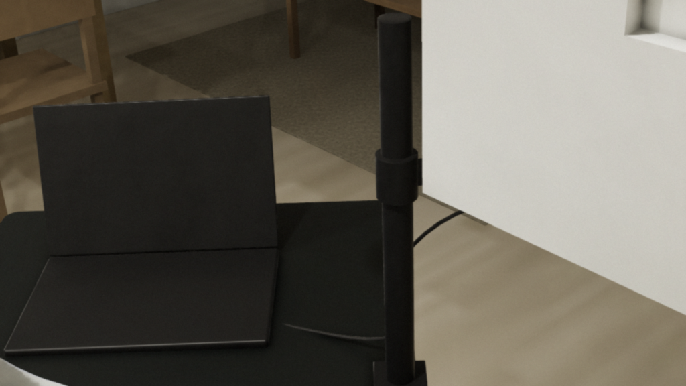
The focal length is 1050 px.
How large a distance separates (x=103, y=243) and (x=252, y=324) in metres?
0.290

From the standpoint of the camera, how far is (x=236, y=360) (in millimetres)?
1233

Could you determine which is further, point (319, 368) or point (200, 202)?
point (200, 202)

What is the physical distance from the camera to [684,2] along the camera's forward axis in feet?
0.652

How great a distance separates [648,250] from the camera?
220 millimetres

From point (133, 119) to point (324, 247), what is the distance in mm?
313

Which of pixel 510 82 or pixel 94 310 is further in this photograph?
pixel 94 310

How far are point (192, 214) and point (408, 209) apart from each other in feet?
1.529

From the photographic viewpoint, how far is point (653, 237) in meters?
0.218

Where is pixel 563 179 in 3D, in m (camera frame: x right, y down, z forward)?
(0.049, -0.003, 0.232)

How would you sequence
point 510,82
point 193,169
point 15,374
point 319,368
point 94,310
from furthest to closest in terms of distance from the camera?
point 193,169, point 94,310, point 319,368, point 15,374, point 510,82

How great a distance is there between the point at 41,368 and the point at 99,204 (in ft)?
0.909

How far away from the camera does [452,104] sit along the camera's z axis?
9.87 inches

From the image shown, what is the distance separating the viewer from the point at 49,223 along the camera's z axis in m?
1.440

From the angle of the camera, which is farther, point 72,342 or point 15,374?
point 72,342

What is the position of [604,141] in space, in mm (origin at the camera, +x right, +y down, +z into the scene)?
(55, -11, 219)

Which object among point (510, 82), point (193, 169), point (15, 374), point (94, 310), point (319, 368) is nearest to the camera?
point (510, 82)

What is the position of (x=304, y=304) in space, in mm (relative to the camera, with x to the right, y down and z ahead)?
(-49, 142, 1330)

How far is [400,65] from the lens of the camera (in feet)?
3.214

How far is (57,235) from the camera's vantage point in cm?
144.4

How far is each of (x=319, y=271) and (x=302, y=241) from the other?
0.085 meters

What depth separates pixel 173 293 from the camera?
134.9 centimetres

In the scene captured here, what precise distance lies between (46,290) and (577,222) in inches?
48.32
